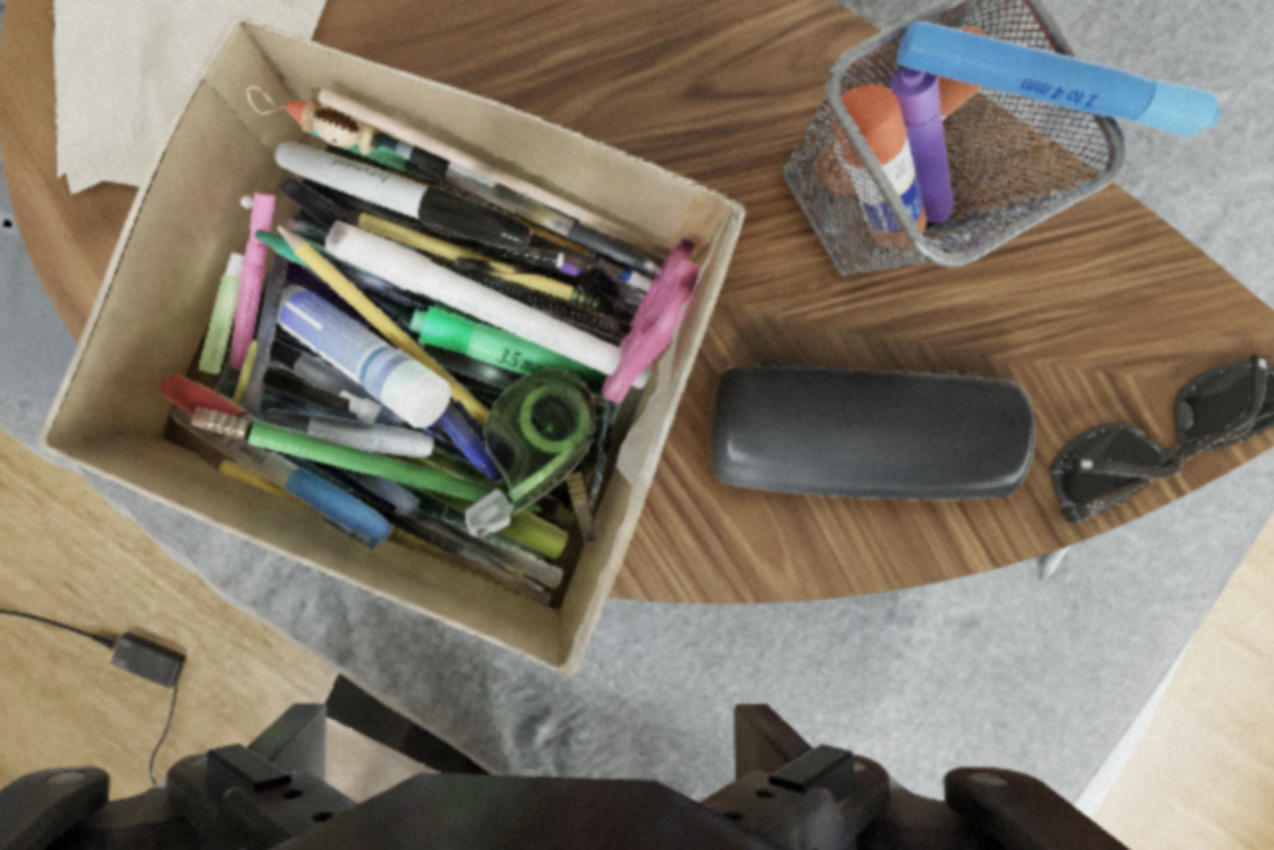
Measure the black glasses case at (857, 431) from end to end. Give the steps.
True size ≈ 15.9 cm
Edge pixels: (708, 423), (1035, 441)
Apparent size = sqrt((1035 - 708)^2 + (441 - 423)^2) = 327 px
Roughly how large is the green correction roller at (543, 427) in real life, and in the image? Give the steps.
True size ≈ 5.7 cm
Edge pixels: (495, 464), (591, 392)
Apparent size = sqrt((591 - 495)^2 + (464 - 392)^2) = 120 px
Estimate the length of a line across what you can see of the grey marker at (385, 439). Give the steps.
True size ≈ 5.4 cm
Edge pixels: (309, 425), (431, 448)
Apparent size = sqrt((431 - 309)^2 + (448 - 425)^2) = 124 px
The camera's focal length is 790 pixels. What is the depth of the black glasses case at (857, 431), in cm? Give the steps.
Depth = focal length * true size / apparent size = 790 * 15.9 / 327 = 38.4 cm
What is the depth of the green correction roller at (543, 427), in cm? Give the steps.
Depth = focal length * true size / apparent size = 790 * 5.7 / 120 = 37.5 cm
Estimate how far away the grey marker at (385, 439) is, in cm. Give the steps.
Depth = focal length * true size / apparent size = 790 * 5.4 / 124 = 34.4 cm
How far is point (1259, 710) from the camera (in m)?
1.294
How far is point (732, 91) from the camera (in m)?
0.434
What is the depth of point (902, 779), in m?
0.859
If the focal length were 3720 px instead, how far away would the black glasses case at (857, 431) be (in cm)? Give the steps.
Depth = focal length * true size / apparent size = 3720 * 15.9 / 327 = 180.9 cm
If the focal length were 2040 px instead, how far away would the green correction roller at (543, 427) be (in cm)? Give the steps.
Depth = focal length * true size / apparent size = 2040 * 5.7 / 120 = 96.9 cm
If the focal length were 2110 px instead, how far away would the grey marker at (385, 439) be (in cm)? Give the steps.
Depth = focal length * true size / apparent size = 2110 * 5.4 / 124 = 91.9 cm
